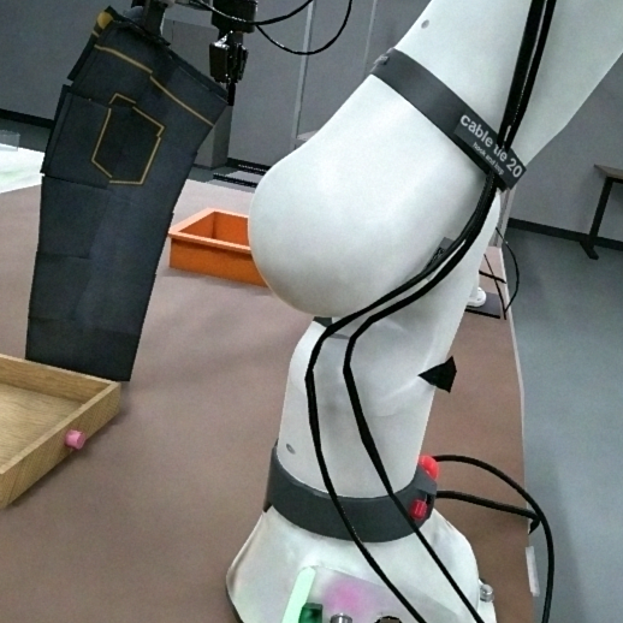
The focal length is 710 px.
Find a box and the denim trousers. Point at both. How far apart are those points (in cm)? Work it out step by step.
Box: pixel (7, 429), depth ≈ 77.2 cm
Denim trousers: pixel (125, 218), depth ≈ 80.2 cm
Difference in the image plane ≈ 26.2 cm
Depth difference = 80.2 - 77.2 = 3.0 cm
Distance = √(difference in the image plane² + depth difference²) = √(26.2² + 3.0²) = 26.4 cm
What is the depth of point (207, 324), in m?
1.174
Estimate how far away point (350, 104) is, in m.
0.416
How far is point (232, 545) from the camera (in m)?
0.674
